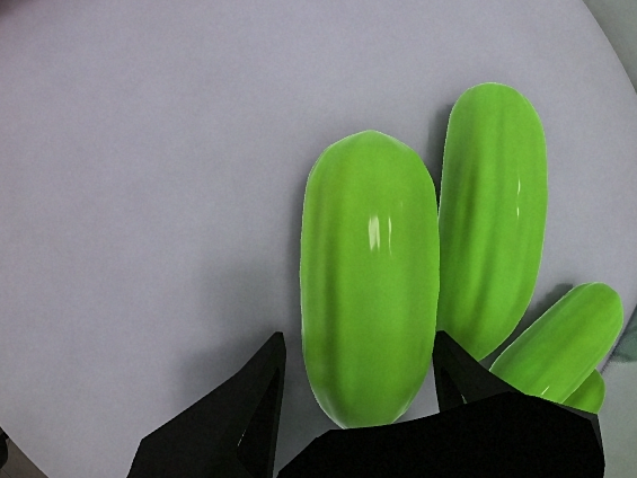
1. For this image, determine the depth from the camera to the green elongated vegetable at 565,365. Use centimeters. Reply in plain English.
Its depth is about 11.2 cm.
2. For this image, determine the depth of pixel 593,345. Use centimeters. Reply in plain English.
Its depth is about 11.3 cm.
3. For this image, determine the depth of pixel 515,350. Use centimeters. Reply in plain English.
Its depth is about 13.6 cm.
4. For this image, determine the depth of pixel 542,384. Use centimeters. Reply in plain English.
Its depth is about 11.3 cm.
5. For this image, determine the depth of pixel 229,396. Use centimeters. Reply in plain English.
Its depth is about 8.0 cm.
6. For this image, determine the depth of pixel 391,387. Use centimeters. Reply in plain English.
Its depth is about 9.5 cm.
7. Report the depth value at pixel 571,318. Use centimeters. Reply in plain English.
About 12.5 cm from the camera.
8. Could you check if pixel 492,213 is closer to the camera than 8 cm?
no
